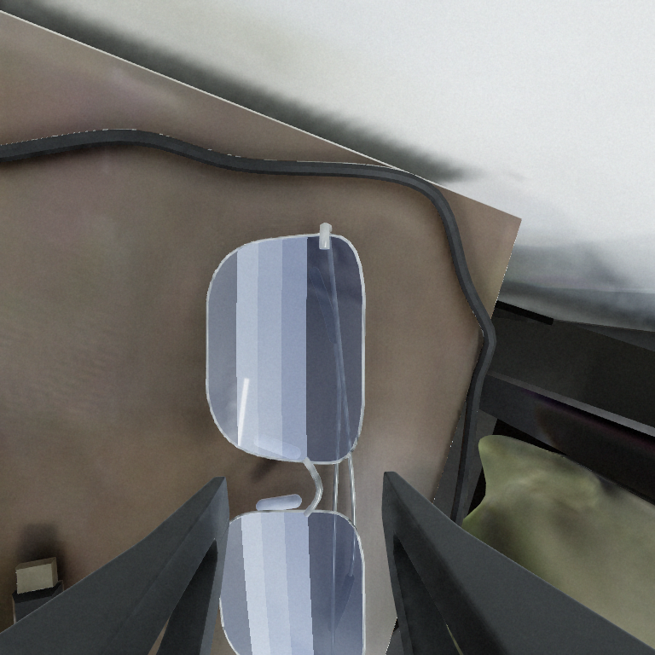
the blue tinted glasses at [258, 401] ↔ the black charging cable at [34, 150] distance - 81 millimeters.
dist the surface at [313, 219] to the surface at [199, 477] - 81 millimeters.
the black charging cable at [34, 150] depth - 103 millimeters.
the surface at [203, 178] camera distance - 116 millimeters.
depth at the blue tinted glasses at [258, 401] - 114 millimeters.
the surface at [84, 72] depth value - 108 millimeters.
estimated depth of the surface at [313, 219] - 124 millimeters.
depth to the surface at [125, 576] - 63 millimeters.
